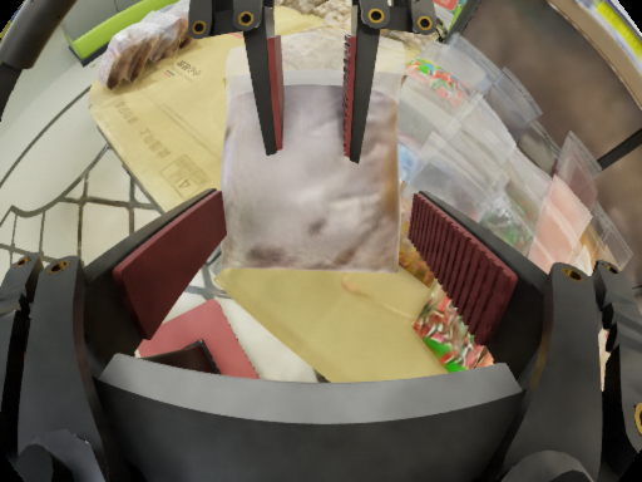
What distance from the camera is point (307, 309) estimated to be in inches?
13.21

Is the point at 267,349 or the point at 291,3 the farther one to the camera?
the point at 267,349

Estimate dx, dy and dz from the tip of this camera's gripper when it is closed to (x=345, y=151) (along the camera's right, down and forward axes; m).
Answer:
(0.014, -0.027, 0.000)

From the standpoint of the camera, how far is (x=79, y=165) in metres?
1.167

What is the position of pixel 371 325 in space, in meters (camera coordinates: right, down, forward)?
(0.069, 0.115, 0.340)

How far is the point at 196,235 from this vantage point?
0.085m

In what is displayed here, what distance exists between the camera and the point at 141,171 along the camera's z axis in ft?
1.172

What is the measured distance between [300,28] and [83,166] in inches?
64.07

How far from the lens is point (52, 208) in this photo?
104.8 cm

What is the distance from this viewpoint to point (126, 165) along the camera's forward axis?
36.4cm

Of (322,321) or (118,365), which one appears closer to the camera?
(118,365)

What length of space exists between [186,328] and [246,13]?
3.883ft

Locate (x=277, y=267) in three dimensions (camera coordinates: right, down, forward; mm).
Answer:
(-26, 16, 154)

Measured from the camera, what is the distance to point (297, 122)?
12.2 centimetres

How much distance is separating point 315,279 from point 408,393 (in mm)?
327

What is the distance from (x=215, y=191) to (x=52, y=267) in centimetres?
7.9

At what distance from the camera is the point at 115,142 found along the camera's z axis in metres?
0.365

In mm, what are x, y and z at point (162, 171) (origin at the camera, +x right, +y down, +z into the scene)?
(-259, -114, 366)

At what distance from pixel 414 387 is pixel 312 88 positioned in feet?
0.461

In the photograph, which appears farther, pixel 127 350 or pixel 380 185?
pixel 380 185

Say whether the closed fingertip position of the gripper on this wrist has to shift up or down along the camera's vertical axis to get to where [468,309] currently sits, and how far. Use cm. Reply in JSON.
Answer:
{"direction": "down", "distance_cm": 3.6}

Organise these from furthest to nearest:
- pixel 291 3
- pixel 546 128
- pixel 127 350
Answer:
pixel 291 3 → pixel 546 128 → pixel 127 350

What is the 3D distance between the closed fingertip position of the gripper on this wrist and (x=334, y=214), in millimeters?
10

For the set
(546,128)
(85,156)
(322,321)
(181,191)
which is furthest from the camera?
(85,156)

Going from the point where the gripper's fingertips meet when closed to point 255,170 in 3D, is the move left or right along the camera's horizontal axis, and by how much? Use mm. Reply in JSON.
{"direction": "left", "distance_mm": 32}

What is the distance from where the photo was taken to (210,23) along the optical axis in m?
0.071

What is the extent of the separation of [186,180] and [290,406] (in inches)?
16.55
